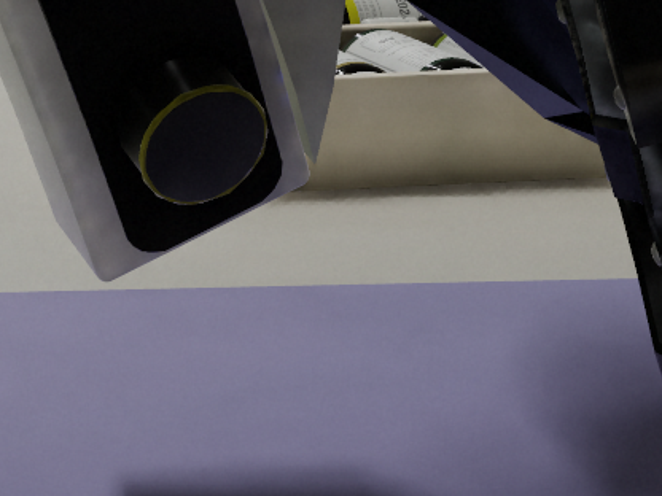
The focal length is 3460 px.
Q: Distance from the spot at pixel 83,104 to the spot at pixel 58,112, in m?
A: Roughly 0.004 m.
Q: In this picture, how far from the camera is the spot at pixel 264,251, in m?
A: Roughly 0.717 m.
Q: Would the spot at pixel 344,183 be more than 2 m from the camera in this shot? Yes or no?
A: No.
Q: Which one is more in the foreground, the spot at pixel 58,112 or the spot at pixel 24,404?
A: The spot at pixel 58,112.
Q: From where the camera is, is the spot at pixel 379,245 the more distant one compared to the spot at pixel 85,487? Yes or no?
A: Yes.
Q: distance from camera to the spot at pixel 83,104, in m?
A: Roughly 0.493 m.
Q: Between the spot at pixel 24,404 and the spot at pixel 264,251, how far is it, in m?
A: Roughly 0.149 m.
